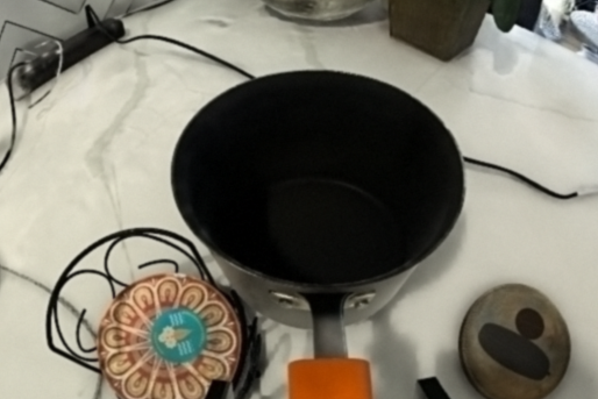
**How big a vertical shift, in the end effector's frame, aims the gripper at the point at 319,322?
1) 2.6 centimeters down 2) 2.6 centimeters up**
2)

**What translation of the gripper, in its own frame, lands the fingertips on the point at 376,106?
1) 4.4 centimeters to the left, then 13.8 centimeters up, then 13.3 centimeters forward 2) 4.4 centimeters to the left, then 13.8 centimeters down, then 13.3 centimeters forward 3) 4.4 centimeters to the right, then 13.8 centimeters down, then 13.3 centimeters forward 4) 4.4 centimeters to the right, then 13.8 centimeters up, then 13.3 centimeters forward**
4)

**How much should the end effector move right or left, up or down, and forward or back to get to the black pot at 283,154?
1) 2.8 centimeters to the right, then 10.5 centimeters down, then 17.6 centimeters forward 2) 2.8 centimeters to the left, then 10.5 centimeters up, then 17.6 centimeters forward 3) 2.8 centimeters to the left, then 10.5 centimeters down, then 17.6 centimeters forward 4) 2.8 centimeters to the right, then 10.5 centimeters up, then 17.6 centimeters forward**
2)

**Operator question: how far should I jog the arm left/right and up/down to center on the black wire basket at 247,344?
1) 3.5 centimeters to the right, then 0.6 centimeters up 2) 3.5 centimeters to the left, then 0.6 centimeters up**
2)

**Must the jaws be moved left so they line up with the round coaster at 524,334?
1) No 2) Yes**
1)

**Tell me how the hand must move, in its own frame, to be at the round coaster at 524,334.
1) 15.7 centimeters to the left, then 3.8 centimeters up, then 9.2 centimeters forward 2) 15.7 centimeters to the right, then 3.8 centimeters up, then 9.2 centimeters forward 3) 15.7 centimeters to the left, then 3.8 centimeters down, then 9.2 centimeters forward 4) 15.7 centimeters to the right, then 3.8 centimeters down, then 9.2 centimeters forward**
4)

